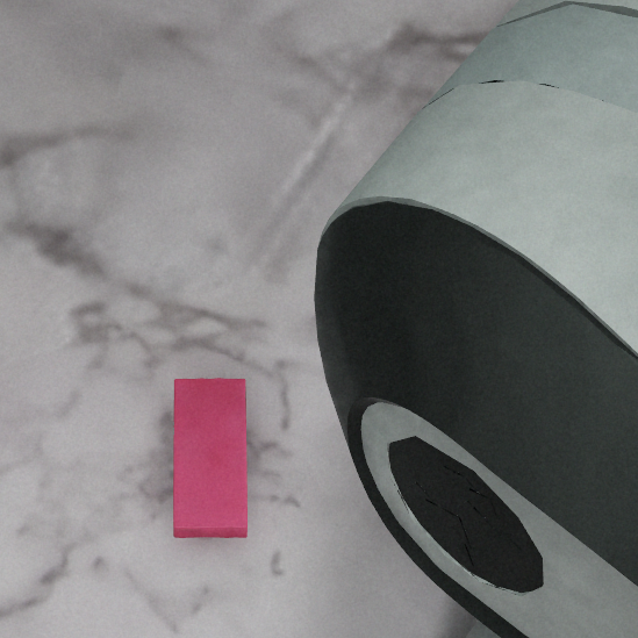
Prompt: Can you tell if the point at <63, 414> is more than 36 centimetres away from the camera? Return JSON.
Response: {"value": true}

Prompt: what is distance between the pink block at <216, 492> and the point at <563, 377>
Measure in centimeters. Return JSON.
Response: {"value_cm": 27.9}

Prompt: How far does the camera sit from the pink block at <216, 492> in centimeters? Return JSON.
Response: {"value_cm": 62.8}

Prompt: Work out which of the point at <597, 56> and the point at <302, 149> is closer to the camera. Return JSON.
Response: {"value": "point at <597, 56>"}

